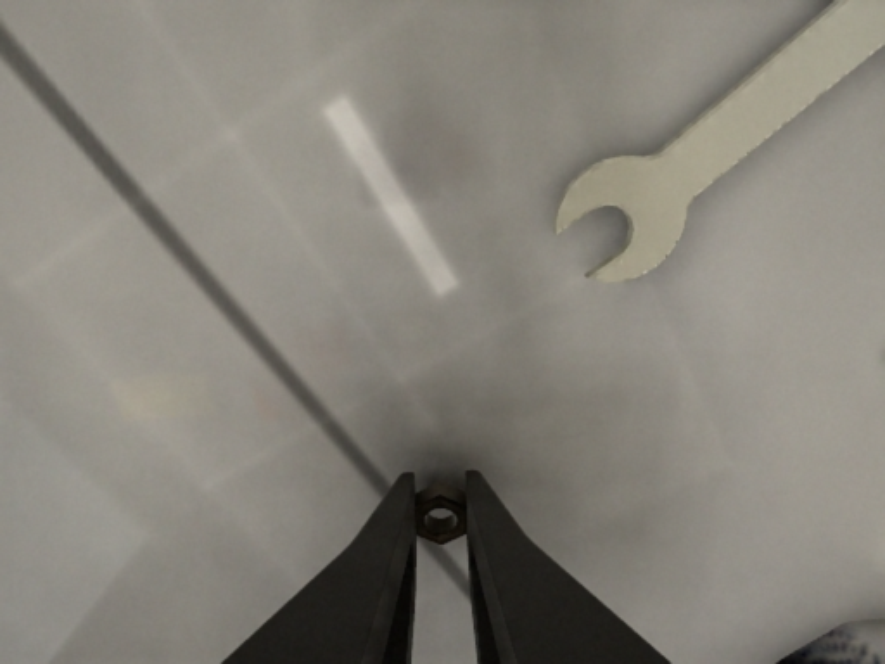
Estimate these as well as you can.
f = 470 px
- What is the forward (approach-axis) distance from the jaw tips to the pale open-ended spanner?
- For the fingertips to be even with the pale open-ended spanner, the arm must advance 0.006 meters.
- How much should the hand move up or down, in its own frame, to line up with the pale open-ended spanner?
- Viewed through the wrist-mounted camera, the pale open-ended spanner is displaced vertically from the gripper's boresight by 0.089 meters up.
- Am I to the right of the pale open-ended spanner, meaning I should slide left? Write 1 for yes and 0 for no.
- 0
